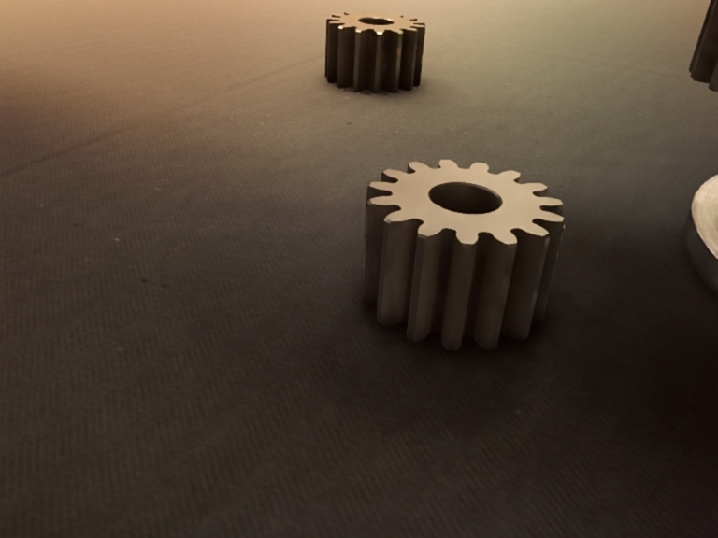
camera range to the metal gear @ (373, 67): 0.29 meters
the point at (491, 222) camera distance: 0.14 meters
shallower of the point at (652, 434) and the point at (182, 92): the point at (652, 434)
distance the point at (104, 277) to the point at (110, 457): 0.06 meters
